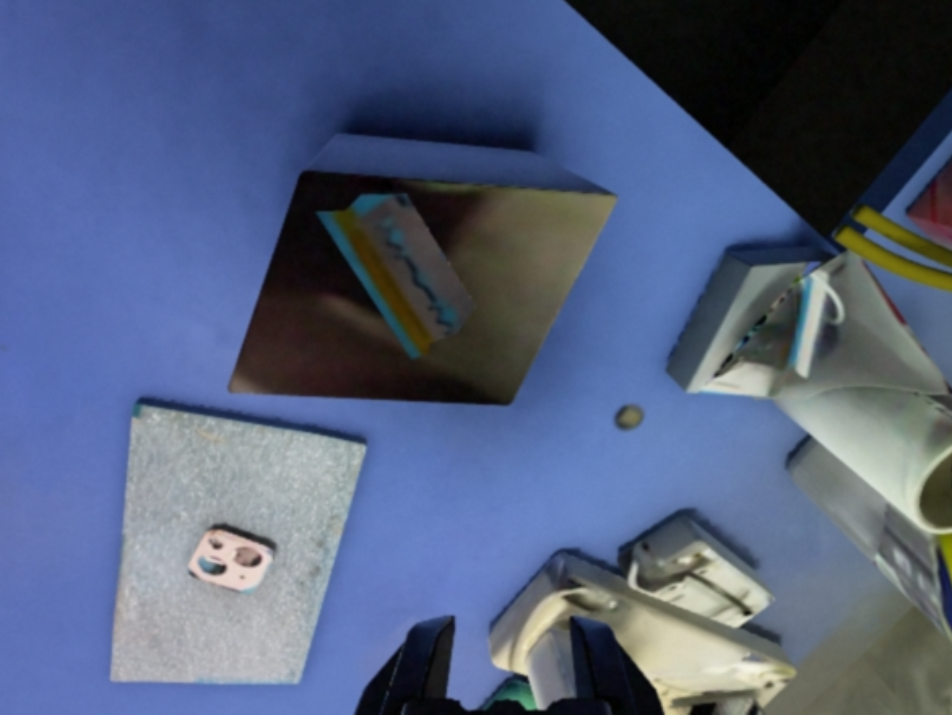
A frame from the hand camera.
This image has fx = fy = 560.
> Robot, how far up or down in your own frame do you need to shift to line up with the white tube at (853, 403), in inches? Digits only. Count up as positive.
2.0
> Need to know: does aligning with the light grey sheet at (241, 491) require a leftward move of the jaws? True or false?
True.
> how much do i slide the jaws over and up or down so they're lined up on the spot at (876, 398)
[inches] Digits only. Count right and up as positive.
(6.7, 2.1)
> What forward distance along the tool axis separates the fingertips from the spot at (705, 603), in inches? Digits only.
6.9
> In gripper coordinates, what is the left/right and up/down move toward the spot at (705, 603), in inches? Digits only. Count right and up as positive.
(4.7, -3.5)
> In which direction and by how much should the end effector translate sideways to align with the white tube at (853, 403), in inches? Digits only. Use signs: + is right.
6.5
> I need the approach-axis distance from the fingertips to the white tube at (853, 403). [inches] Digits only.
4.0
